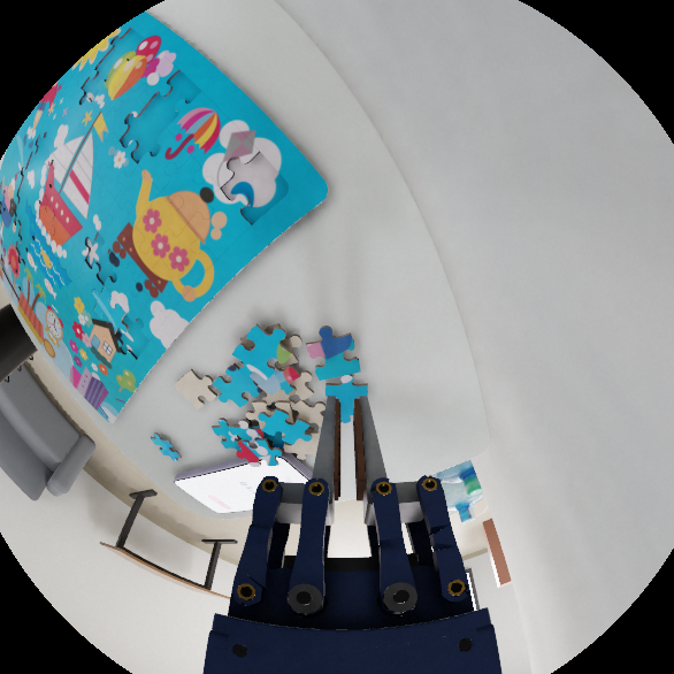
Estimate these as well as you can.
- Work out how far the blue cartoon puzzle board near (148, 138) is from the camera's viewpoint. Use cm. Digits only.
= 9.6
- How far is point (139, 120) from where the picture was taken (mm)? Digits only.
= 89
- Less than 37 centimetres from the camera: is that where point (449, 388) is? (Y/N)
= Y.
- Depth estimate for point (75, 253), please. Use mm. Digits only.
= 122
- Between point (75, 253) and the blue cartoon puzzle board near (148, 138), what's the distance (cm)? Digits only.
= 10.1
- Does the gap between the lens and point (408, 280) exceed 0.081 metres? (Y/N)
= Y.
